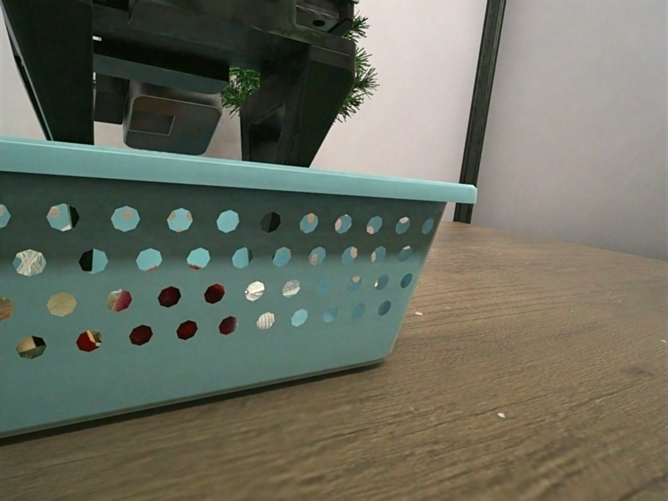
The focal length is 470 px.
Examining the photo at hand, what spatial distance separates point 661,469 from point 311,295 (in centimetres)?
12.9

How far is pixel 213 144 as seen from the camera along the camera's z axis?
0.75 m

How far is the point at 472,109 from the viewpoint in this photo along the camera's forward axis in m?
1.07

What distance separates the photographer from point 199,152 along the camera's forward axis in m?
0.25

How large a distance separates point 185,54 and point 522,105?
97.9 centimetres

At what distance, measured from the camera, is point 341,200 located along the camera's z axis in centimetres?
16.3

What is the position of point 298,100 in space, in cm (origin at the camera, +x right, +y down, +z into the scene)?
(-1.2, -4.9, 15.4)

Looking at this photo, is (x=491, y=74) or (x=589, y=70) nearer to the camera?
(x=589, y=70)

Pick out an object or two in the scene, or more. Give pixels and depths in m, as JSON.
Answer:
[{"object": "light blue plastic basket", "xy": [300, 332], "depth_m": 0.175}]

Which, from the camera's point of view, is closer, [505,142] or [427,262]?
[427,262]

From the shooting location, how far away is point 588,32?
894 mm

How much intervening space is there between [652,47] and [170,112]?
903 millimetres

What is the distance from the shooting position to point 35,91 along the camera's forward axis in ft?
0.40

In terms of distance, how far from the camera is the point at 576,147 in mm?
914

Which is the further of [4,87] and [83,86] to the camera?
[4,87]

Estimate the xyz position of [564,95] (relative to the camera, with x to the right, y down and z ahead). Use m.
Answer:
(0.456, -0.307, 0.933)

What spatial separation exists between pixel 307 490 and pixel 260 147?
129mm

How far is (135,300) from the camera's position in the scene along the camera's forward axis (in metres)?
0.14
